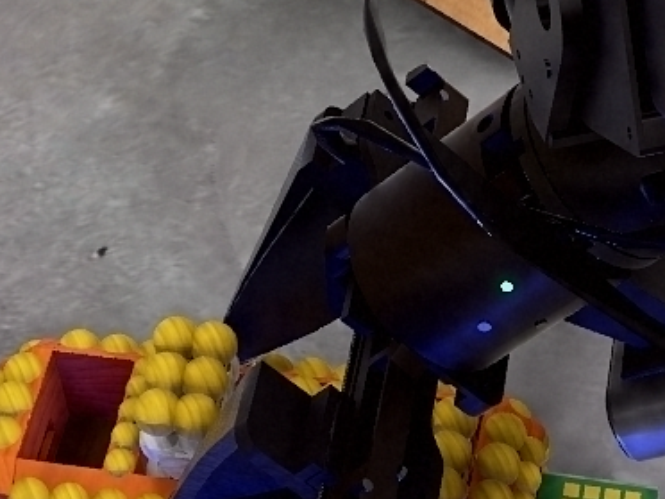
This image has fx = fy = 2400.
- Is the point at (276, 424) nearer than 280 mm to the camera or not?
- no
- How long would a straight line from the point at (77, 149) to the point at (254, 351) be?
- 162 mm
- What is the distance between the camera and the point at (612, 471)?
- 751 mm
- How far off is the point at (74, 270) from the point at (283, 489)?
- 186 mm
